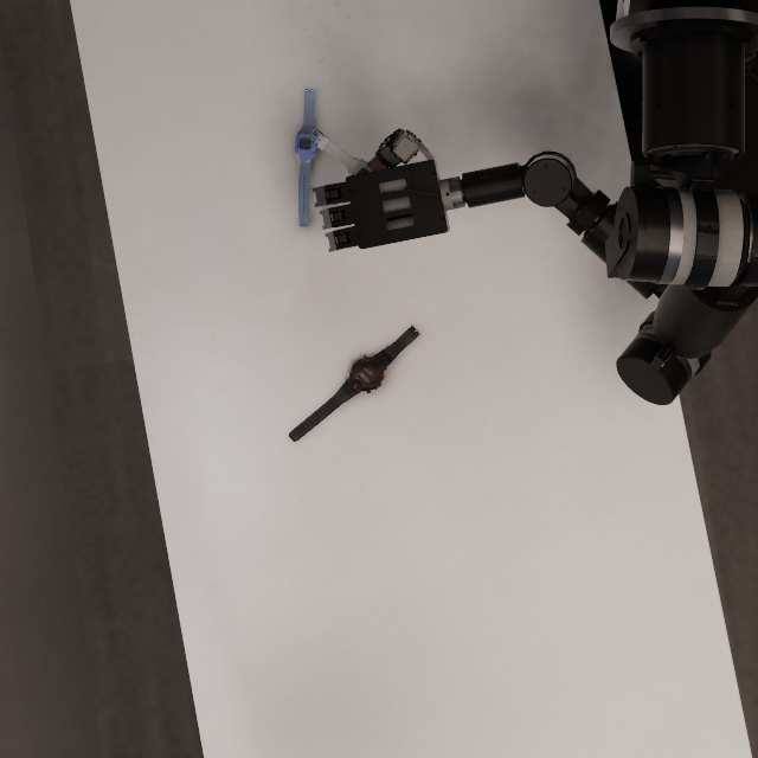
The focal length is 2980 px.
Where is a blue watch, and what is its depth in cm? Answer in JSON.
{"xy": [301, 145], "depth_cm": 454.6}
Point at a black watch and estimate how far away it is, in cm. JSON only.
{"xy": [368, 379], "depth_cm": 449.2}
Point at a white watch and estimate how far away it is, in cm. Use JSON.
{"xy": [358, 166], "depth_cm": 440.2}
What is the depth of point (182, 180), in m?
4.560
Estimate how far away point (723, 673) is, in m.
4.423
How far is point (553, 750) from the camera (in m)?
4.422
